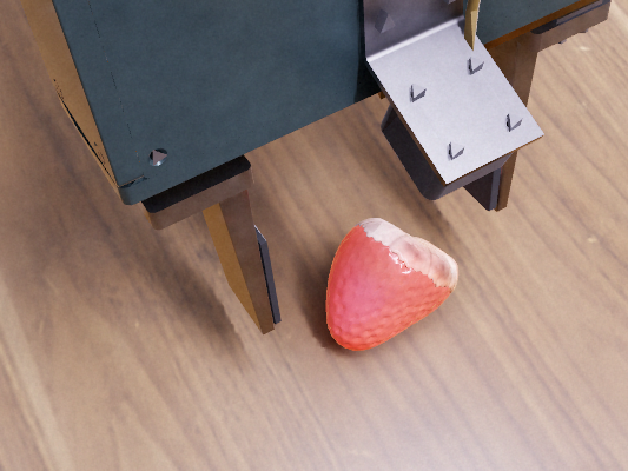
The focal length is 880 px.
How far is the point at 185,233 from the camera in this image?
0.32 metres

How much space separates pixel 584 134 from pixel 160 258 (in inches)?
6.89

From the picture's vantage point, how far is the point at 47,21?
0.17m

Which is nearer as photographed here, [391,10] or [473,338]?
[391,10]

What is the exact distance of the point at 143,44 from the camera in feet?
0.55

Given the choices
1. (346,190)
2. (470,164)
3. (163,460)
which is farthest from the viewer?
(346,190)

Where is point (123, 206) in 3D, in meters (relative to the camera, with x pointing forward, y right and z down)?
(0.328, -0.072, -0.011)

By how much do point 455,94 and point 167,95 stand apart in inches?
2.55

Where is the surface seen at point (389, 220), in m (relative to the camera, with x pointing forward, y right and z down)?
(0.330, 0.028, -0.006)

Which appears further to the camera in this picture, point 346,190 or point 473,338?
point 346,190

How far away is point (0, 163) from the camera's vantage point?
335 millimetres

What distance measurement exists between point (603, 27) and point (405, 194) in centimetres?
12.5

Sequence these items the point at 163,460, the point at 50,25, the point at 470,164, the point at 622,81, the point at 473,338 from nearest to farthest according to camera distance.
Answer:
the point at 50,25, the point at 470,164, the point at 163,460, the point at 473,338, the point at 622,81

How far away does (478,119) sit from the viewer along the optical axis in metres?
0.20

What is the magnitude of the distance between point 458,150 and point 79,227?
0.584 feet

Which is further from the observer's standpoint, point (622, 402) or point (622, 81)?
point (622, 81)

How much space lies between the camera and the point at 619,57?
37.3 centimetres

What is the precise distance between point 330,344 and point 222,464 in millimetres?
55

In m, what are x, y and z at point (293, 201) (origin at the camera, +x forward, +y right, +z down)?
(0.332, -0.008, -0.013)

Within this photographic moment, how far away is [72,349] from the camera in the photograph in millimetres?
301

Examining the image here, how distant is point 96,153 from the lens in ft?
0.64

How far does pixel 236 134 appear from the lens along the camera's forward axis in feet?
0.64

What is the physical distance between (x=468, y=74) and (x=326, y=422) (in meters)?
0.14
